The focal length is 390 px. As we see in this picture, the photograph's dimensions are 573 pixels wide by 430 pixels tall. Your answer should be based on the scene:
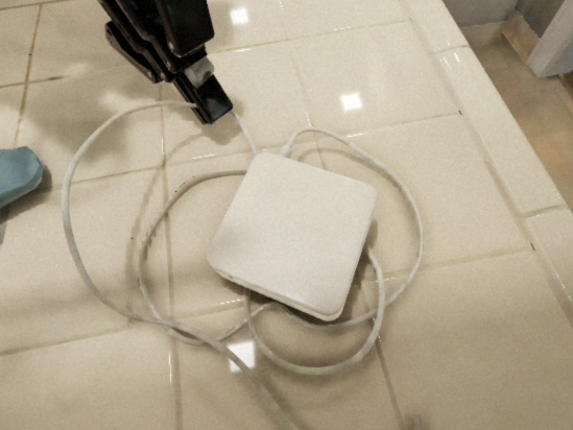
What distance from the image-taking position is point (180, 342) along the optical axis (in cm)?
22.0

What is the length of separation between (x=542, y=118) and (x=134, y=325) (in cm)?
165.7

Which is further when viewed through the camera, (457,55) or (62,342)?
(457,55)

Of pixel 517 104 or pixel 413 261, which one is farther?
pixel 517 104

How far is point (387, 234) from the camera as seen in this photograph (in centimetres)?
24.9

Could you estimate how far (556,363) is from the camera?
21.3 cm

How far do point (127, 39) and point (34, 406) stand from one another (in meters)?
0.224

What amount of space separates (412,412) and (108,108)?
0.965 feet

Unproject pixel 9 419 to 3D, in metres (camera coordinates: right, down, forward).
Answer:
(-0.145, 0.107, 0.203)

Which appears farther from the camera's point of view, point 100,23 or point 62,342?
point 100,23

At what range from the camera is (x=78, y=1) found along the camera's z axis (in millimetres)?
371

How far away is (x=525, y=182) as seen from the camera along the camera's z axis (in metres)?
0.263

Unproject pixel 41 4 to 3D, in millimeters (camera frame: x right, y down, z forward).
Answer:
(-239, -205, 371)

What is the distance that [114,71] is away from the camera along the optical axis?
0.324 metres

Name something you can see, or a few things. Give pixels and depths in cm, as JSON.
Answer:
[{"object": "white power adapter", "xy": [293, 205], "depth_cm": 22.3}]

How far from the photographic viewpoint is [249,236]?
8.53 inches

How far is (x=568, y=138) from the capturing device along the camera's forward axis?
1.413 metres

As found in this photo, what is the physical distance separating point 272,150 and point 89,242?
5.42 inches
